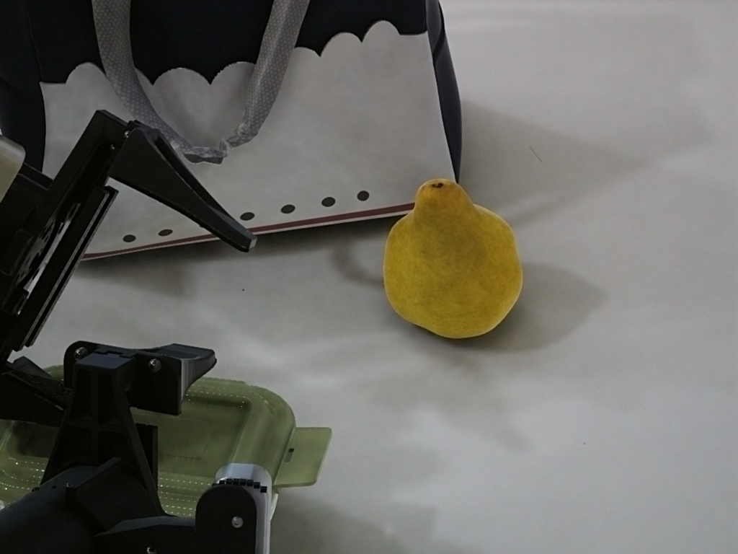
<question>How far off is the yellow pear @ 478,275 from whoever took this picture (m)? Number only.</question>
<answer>1.51</answer>
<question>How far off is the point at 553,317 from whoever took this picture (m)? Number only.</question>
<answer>1.57</answer>
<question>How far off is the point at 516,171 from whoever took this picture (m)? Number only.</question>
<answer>1.67</answer>
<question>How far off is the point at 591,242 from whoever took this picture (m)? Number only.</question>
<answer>1.62</answer>
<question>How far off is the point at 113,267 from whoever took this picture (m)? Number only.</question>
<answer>1.61</answer>
